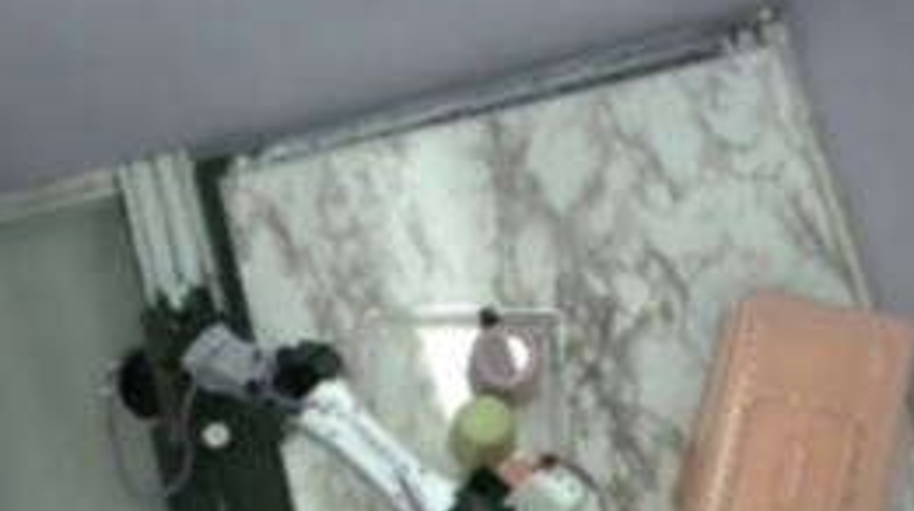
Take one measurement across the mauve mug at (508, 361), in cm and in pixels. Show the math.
Real size: about 8.6 cm
Edge pixels: (469, 351), (542, 371)
Size in pixels = sqrt((542 - 469)^2 + (371 - 351)^2) = 76 px
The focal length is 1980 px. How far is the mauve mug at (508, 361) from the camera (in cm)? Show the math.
Depth = focal length * real size / size in pixels = 1980 * 8.6 / 76 = 224.1 cm
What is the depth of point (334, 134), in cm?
247.6
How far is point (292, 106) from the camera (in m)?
2.427
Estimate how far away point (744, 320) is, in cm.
213.8
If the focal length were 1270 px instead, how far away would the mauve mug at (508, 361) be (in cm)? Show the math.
Depth = focal length * real size / size in pixels = 1270 * 8.6 / 76 = 143.7 cm
